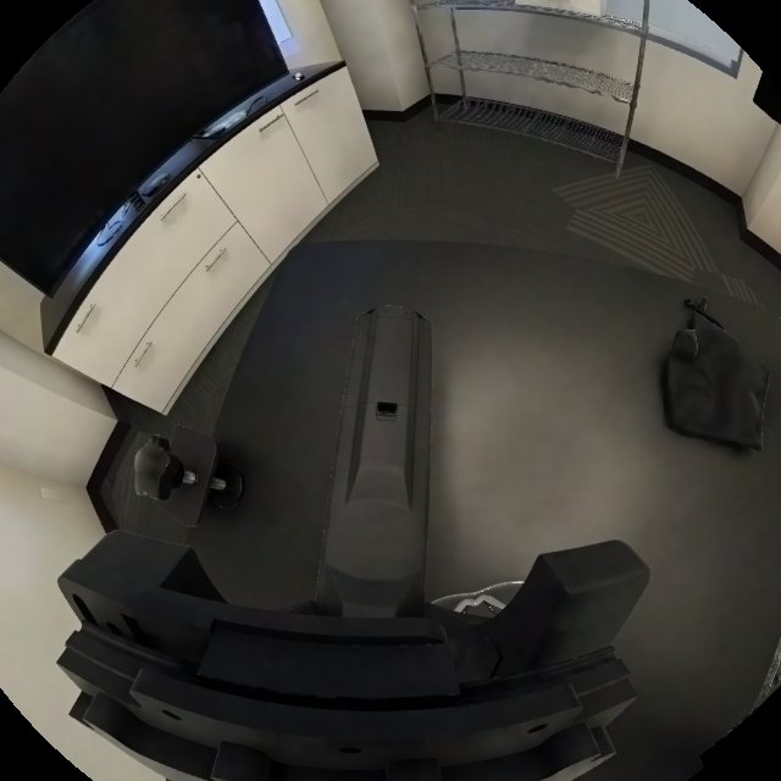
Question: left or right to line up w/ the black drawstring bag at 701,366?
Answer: right

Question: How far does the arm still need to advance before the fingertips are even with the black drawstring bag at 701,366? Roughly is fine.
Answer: about 7 centimetres

